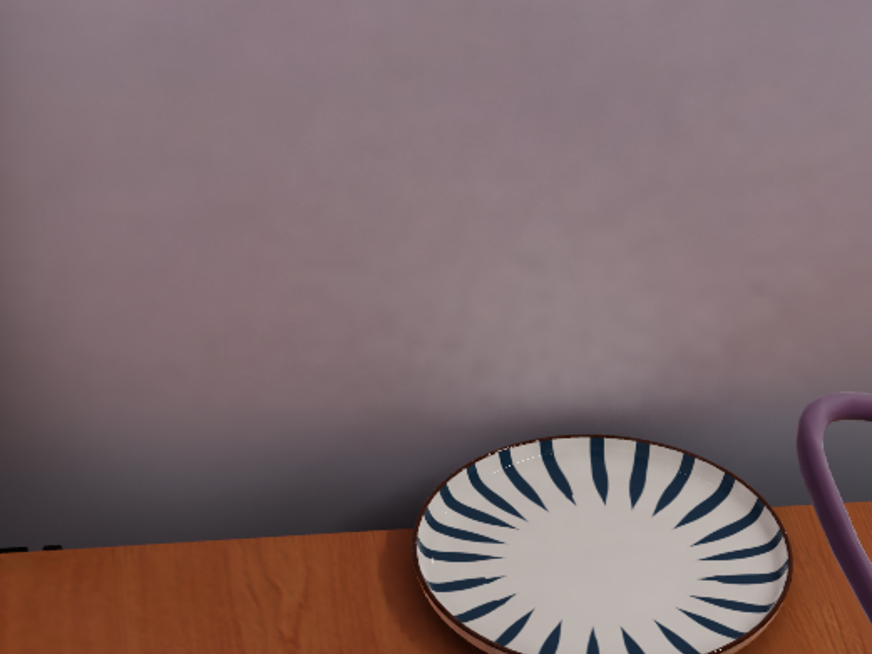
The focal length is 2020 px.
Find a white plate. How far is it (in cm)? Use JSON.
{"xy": [541, 567], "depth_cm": 108.8}
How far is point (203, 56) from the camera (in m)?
1.015
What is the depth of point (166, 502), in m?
1.175
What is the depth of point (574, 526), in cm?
111.7
